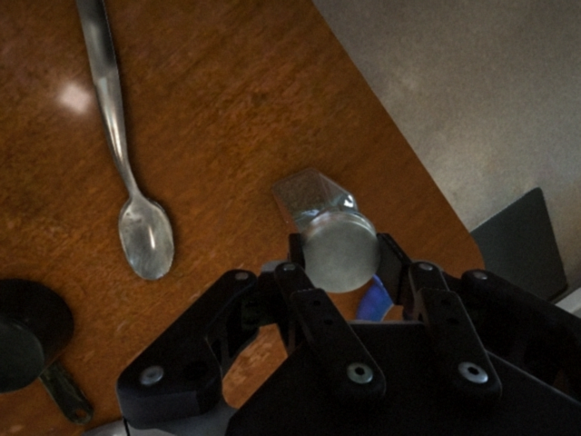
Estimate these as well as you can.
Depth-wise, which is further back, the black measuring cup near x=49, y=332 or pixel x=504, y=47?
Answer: That would be pixel x=504, y=47.
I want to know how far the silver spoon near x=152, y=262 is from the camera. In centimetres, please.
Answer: It's about 25 cm away.
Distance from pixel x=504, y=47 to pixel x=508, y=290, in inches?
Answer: It comes to 53 in.
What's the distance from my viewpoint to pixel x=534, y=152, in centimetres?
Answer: It's roughly 125 cm from the lens.
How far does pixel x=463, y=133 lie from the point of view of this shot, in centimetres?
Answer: That's 115 cm.
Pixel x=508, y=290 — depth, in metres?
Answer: I'd say 0.11 m.
